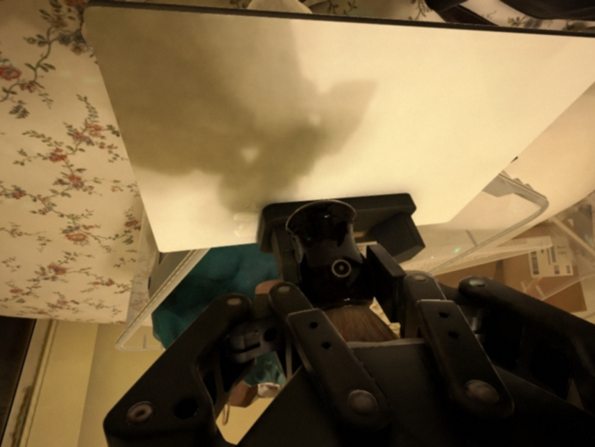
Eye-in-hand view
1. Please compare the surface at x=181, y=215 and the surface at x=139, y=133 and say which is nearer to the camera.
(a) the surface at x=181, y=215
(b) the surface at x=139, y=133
b
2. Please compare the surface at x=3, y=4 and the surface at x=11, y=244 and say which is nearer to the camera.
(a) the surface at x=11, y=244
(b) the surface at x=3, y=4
b
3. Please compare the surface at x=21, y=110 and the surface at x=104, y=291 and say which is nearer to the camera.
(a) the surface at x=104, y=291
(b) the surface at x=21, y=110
b
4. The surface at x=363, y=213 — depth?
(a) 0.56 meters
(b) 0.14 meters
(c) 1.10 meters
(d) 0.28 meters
d
